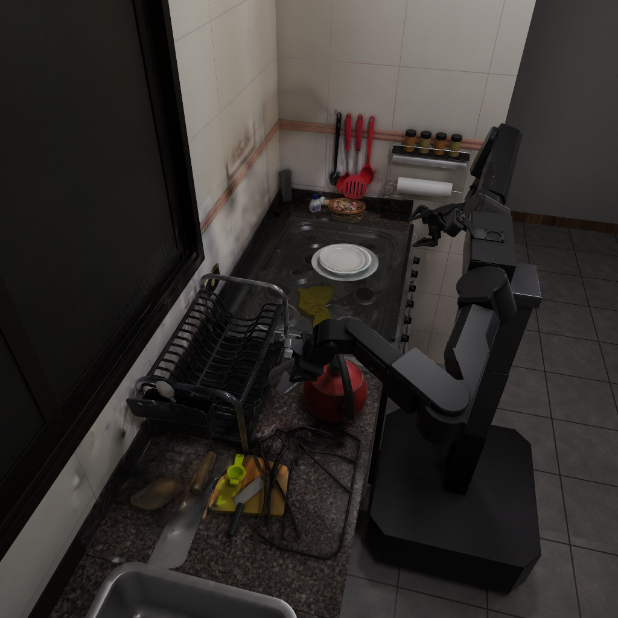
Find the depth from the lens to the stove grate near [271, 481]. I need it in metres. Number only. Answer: 1.33
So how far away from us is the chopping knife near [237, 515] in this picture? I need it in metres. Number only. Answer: 1.26
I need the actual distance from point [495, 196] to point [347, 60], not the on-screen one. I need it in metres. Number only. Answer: 0.87
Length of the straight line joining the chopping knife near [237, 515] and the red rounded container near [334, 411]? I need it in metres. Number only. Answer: 0.38
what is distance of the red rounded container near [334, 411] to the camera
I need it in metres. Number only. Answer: 1.47
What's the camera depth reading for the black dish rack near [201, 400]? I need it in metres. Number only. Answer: 1.27
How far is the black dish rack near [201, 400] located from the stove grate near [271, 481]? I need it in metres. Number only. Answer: 0.28
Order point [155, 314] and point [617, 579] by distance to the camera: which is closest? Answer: point [155, 314]
